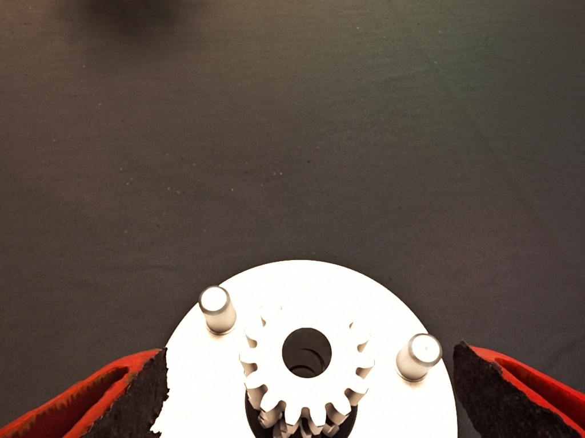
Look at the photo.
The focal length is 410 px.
**Question:** Compute the depth of the gear at (291, 324) in camera coordinates.
**Answer:** Somewhere near 0.133 meters.

**Question:** What's the camera depth reading for the surface at (381, 404)?
**Answer:** I'd estimate 0.184 meters.

**Question:** The surface at (125, 52) closer than the surface at (53, 138)? True or false?
**Answer:** False

